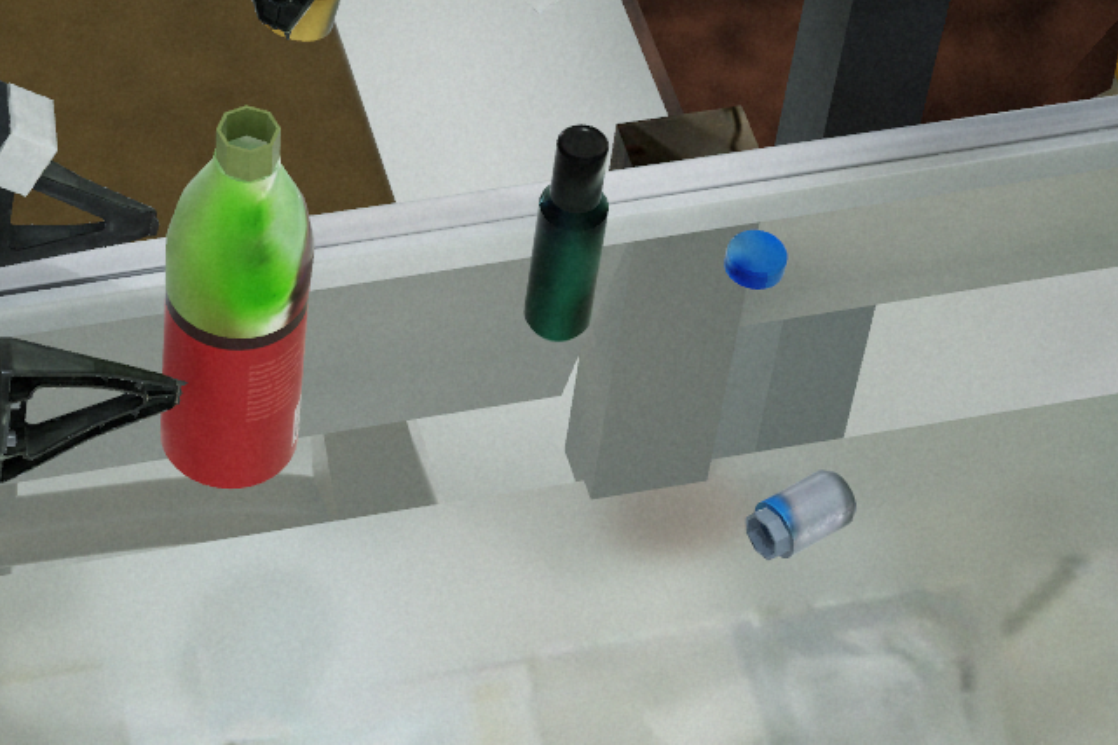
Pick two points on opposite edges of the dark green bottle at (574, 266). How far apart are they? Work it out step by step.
Actual span ≈ 2.9 cm
Edge pixels: (530, 259), (599, 270)
Span in the image = √((599 − 530)² + (270 − 259)²) = 70 px
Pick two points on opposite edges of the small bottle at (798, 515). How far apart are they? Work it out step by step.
Actual span ≈ 4.5 cm
Edge pixels: (751, 542), (850, 488)
Span in the image = √((850 − 751)² + (542 − 488)²) = 113 px
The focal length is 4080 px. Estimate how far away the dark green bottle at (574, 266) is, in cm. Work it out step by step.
Depth = focal length × actual span ÷ span in the image = 4080 × 2.9 ÷ 70 = 169.0 cm
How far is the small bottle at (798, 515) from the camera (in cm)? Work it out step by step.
Depth = focal length × actual span ÷ span in the image = 4080 × 4.5 ÷ 113 = 162.5 cm
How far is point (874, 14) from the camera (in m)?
1.944
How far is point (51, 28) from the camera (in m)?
2.265
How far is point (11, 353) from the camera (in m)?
1.540
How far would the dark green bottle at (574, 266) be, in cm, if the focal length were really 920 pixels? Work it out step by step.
Depth = focal length × actual span ÷ span in the image = 920 × 2.9 ÷ 70 = 38.1 cm
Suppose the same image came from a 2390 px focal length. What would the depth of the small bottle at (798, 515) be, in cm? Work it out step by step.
Depth = focal length × actual span ÷ span in the image = 2390 × 4.5 ÷ 113 = 95.2 cm
